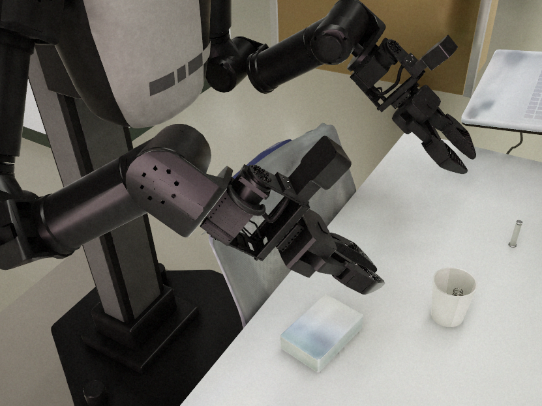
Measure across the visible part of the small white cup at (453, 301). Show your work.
Real size ≈ 9.8 cm
Edges: (453, 327), (455, 267)
Apparent size = sqrt((455 - 453)^2 + (327 - 267)^2) = 60 px
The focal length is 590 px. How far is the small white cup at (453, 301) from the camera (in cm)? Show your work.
Distance from the camera = focal length * real size / apparent size = 590 * 9.8 / 60 = 96.4 cm
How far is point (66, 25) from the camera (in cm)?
85.3
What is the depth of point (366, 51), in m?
1.057
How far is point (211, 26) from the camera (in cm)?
115.2
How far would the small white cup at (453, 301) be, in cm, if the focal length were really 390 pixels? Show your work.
Distance from the camera = focal length * real size / apparent size = 390 * 9.8 / 60 = 63.7 cm
